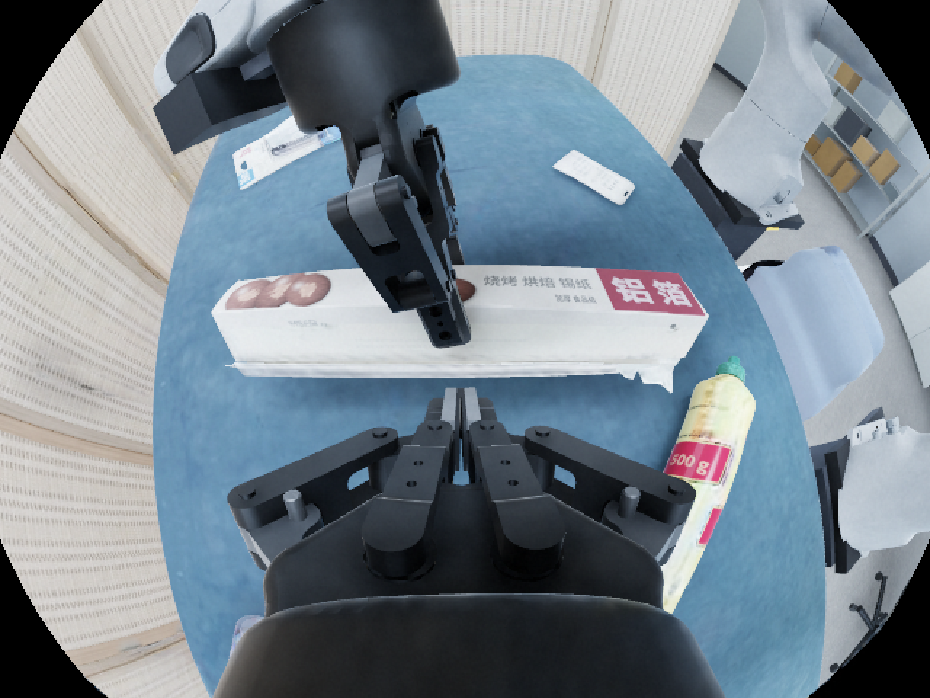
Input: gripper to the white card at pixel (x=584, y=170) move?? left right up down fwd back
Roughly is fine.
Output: About 16 cm to the right, 19 cm up and 27 cm forward.
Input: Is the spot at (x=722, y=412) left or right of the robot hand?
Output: Right for the spot at (x=722, y=412).
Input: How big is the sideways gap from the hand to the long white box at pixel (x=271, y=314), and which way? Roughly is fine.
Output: Approximately 11 cm to the left.
